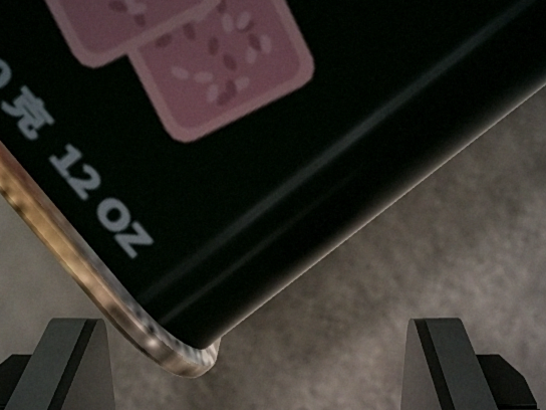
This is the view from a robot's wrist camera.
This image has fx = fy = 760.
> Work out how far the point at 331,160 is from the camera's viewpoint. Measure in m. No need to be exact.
About 0.10m.
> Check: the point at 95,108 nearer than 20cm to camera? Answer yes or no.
Yes.
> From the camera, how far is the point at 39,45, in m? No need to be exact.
About 0.09m.
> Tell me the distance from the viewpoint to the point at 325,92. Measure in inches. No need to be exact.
About 4in.
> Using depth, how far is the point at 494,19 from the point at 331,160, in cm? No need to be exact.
About 3cm.
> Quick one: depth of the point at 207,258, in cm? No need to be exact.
About 10cm.
